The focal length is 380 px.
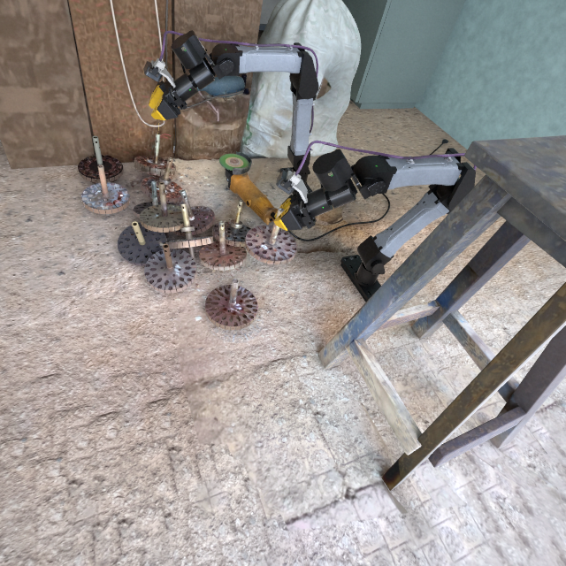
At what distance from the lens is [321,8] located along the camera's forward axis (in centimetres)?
129.2

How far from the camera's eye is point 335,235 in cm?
132.2

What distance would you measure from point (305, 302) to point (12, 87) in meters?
1.028

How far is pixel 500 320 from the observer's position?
47.05 inches

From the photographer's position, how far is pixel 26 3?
0.959 meters

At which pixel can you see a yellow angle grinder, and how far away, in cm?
[248,188], 130.2 cm

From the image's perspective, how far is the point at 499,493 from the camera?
33.06 inches

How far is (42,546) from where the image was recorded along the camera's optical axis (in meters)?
0.641

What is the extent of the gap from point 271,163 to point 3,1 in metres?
0.908

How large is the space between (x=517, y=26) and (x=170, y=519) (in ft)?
7.143

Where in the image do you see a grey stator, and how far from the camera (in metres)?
[101, 195], 1.185 metres

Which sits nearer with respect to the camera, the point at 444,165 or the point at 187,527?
the point at 187,527

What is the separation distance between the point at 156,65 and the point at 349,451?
105.0 cm

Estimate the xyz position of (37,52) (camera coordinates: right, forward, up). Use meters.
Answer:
(-0.671, 1.043, 0.630)

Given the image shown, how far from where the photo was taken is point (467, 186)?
0.903 m

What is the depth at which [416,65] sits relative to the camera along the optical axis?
6.485 ft

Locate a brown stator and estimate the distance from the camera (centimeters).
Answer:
[246,309], 100.1 centimeters

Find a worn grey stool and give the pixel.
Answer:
(520,184)

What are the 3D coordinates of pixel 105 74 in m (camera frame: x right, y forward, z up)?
(-0.531, 1.141, 0.623)

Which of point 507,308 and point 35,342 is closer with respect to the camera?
point 35,342

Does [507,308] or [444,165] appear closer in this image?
[444,165]

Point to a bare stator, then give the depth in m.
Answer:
[178, 269], 1.047 m
